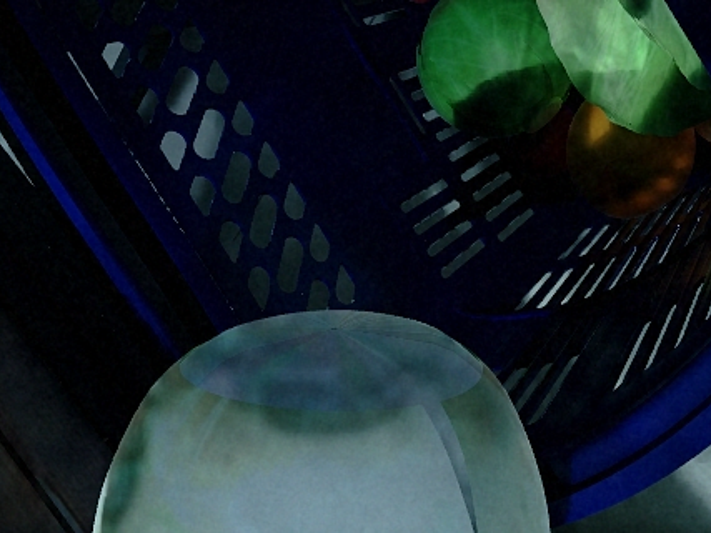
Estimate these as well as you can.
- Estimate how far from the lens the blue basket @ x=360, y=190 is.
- Around 53.4 cm
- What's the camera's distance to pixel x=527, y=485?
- Around 11.9 cm
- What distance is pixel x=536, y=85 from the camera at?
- Around 54.5 cm
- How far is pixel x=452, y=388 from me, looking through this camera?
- Around 11.7 cm
